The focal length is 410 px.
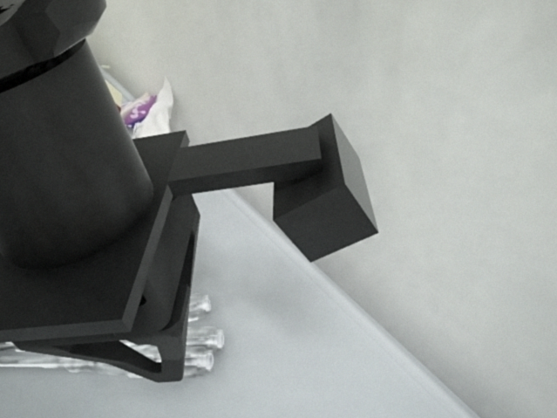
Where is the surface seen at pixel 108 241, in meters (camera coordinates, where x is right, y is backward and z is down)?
(-0.055, -0.129, 0.011)

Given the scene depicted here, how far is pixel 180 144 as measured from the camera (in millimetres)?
175

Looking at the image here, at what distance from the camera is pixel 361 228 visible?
0.124m

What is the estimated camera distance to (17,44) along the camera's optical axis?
0.304 feet

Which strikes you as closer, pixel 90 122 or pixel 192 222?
pixel 90 122

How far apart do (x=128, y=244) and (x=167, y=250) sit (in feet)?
0.076

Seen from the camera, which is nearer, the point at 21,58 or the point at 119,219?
the point at 21,58

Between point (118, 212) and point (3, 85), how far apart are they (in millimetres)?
46

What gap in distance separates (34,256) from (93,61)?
62 millimetres

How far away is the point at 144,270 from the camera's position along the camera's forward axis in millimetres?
123

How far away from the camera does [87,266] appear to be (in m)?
0.124

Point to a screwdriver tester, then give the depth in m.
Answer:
(216, 344), 0.234 m

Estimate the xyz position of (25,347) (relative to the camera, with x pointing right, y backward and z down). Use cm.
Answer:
(-9.4, -14.3, 5.1)

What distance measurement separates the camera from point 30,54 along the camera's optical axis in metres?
0.095

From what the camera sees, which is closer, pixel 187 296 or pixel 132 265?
pixel 132 265

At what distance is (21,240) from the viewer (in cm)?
11.8

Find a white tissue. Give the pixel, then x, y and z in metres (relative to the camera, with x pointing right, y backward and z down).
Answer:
(159,110), at (-0.121, -0.411, -0.098)

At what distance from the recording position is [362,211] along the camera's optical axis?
4.72 inches
